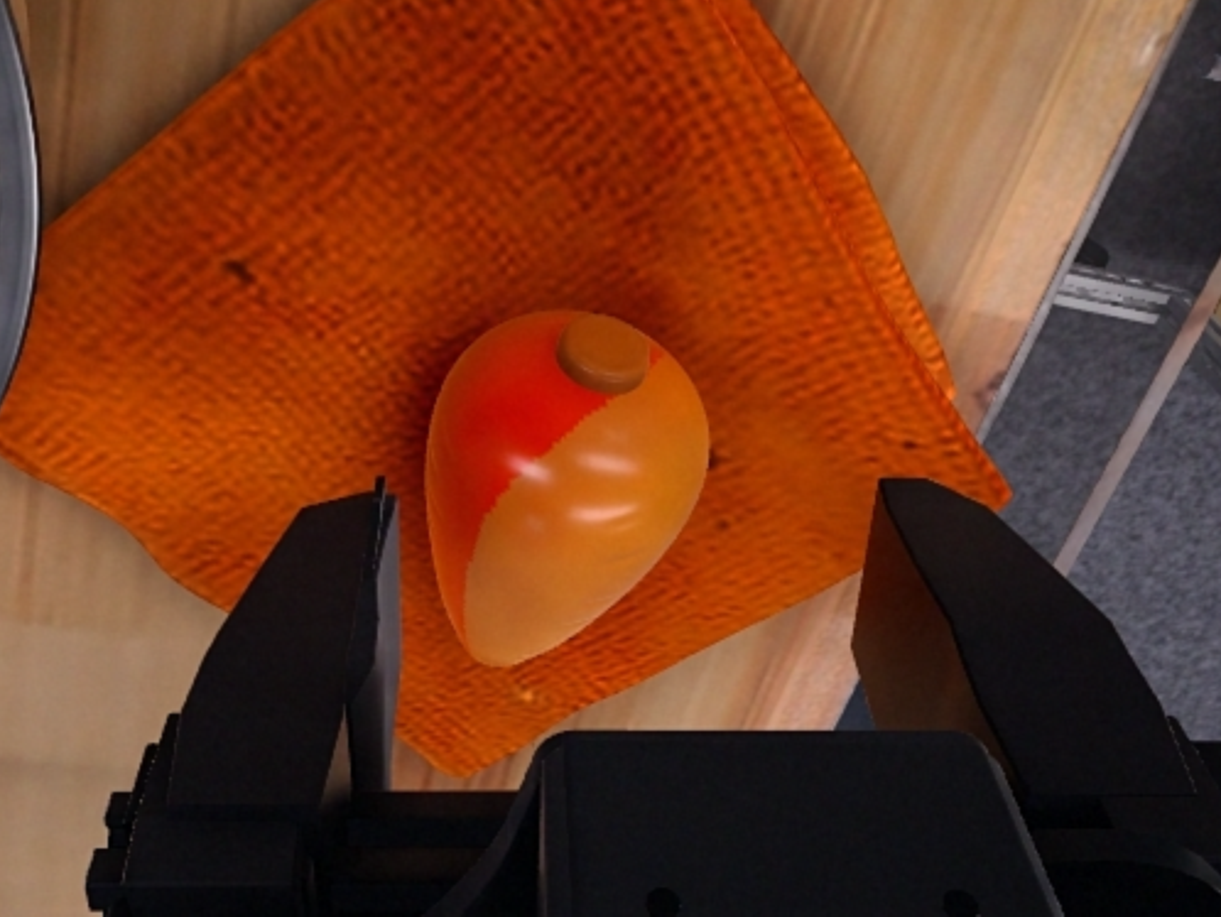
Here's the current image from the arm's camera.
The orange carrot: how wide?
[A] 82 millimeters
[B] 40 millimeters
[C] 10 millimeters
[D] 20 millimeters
B

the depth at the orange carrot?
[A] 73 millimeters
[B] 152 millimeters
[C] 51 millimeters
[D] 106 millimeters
B

